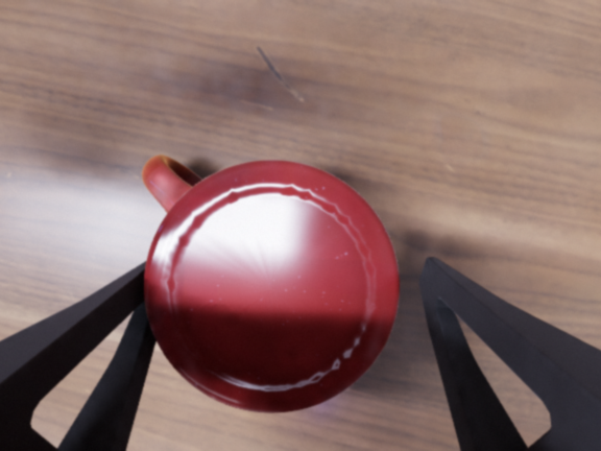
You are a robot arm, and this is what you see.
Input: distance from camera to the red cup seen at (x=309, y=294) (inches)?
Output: about 4.0 in
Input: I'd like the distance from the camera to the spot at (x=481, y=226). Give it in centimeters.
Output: about 18.1 cm
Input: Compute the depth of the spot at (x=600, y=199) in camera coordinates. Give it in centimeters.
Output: about 18.1 cm
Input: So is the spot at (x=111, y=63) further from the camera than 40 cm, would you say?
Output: no
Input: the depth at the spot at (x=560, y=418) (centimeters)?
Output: about 6.0 cm
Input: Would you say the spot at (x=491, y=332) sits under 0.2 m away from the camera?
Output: yes
